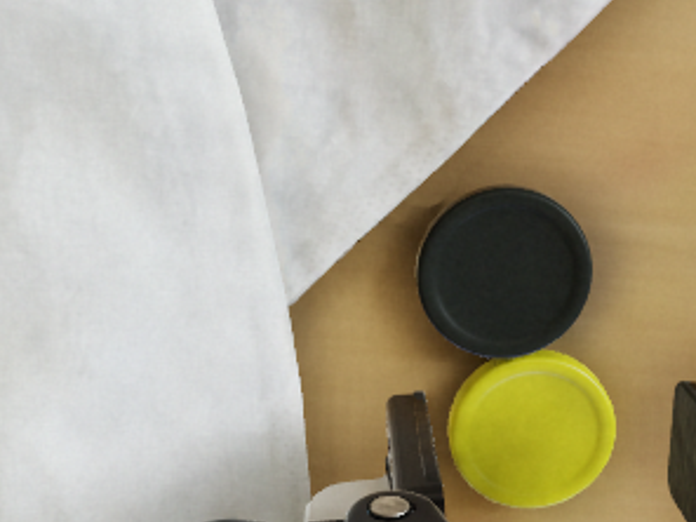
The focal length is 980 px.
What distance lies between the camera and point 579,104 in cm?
17.3

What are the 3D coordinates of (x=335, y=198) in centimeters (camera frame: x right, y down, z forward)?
(-0.2, -1.0, 16.7)

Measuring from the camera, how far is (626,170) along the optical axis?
0.176m

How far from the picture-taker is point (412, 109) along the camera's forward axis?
0.530 ft

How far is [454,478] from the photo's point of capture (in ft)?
0.630

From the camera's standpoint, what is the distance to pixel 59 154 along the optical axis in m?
0.154

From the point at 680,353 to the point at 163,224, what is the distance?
0.099 metres

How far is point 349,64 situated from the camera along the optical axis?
0.161 metres

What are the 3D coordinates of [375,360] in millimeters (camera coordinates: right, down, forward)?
(5, 19, 186)

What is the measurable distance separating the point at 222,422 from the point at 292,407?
0.041 feet

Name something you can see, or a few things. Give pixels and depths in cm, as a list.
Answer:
- black disc [504,243]: 17.4 cm
- yellow disc [530,457]: 18.5 cm

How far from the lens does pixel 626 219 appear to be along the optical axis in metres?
0.178

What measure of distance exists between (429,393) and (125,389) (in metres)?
0.057

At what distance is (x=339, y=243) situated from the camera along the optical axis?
0.169 metres
